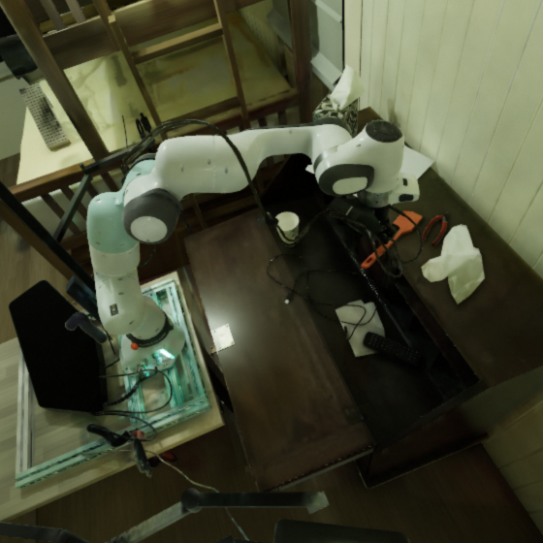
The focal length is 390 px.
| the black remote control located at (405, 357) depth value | 114 cm |
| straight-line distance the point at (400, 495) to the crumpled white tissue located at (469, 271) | 116 cm |
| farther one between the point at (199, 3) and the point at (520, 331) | the point at (199, 3) |
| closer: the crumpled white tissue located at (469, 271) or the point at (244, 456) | the crumpled white tissue located at (469, 271) |
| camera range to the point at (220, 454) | 185 cm |
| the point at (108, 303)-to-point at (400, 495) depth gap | 75 cm |
